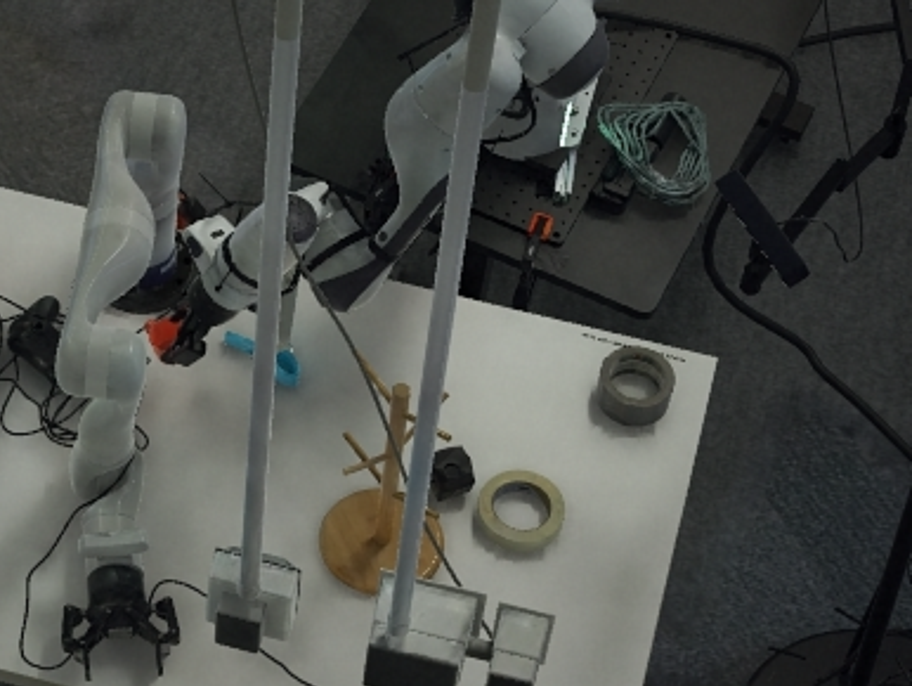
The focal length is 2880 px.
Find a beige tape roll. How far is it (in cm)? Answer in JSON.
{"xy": [494, 488], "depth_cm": 384.8}
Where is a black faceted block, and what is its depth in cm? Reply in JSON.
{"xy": [447, 469], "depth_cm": 383.5}
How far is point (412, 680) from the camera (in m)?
3.348
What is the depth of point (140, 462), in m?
3.820
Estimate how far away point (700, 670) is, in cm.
456.6
